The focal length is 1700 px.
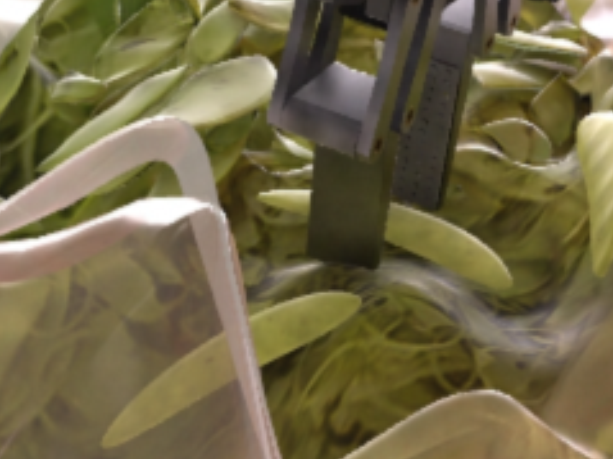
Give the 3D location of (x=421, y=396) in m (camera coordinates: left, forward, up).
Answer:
(-0.033, 0.488, -0.047)

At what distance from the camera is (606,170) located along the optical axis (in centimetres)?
54.1

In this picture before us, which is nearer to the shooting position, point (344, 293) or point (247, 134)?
point (344, 293)

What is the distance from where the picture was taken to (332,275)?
20.55 inches

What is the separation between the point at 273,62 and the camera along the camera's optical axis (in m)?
0.619

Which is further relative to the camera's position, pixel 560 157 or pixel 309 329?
pixel 560 157

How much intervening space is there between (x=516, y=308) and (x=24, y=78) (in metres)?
0.190

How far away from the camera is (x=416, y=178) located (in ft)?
1.833

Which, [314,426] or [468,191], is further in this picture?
[468,191]

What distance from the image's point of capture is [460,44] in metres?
0.531

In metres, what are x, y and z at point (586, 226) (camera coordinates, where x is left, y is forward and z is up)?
(-0.090, 0.546, 0.001)

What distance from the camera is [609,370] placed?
1.620ft

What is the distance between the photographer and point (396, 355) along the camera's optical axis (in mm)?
492

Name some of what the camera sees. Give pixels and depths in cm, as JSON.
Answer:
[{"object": "green pea pod", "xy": [427, 244], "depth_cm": 53.5}]

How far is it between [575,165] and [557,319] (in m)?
0.065

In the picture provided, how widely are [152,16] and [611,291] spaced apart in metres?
0.201

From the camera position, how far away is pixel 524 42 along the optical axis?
631 millimetres

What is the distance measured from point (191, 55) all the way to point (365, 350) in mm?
157
